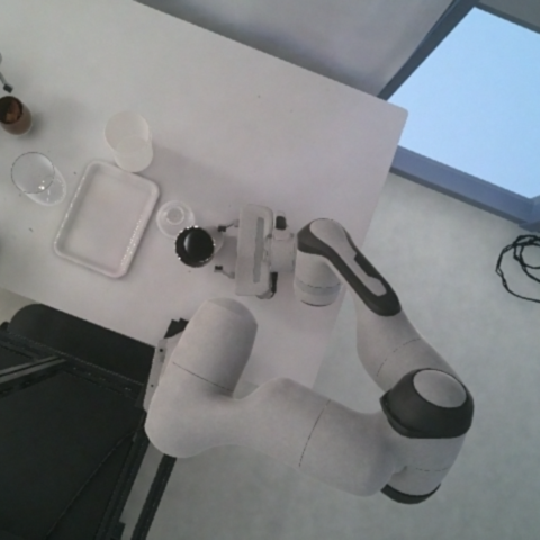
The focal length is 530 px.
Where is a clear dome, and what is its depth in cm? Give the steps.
Location: (161, 224)
Edge pixels: (158, 229), (189, 207)
Apparent size = √((189 − 158)² + (229 − 207)²) = 38 px
Real size ≈ 8.5 cm
Distance = focal length × real size ÷ apparent size = 530 × 8.5 ÷ 38 = 118.6 cm
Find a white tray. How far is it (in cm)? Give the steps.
Location: (111, 190)
Edge pixels: (86, 266), (126, 171)
Apparent size = √((126 − 86)² + (266 − 171)²) = 103 px
Real size ≈ 23.7 cm
Distance = focal length × real size ÷ apparent size = 530 × 23.7 ÷ 103 = 122.0 cm
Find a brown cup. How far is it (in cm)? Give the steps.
Location: (5, 100)
Edge pixels: (1, 127), (24, 104)
Apparent size = √((24 − 1)² + (127 − 104)²) = 33 px
Real size ≈ 7.4 cm
Distance = focal length × real size ÷ apparent size = 530 × 7.4 ÷ 33 = 118.8 cm
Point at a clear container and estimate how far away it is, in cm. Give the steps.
Location: (48, 182)
Edge pixels: (25, 193), (53, 164)
Apparent size = √((53 − 25)² + (193 − 164)²) = 40 px
Real size ≈ 8.8 cm
Distance = focal length × real size ÷ apparent size = 530 × 8.8 ÷ 40 = 116.6 cm
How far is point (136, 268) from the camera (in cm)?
120.9
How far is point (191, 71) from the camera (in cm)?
126.2
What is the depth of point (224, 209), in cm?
123.5
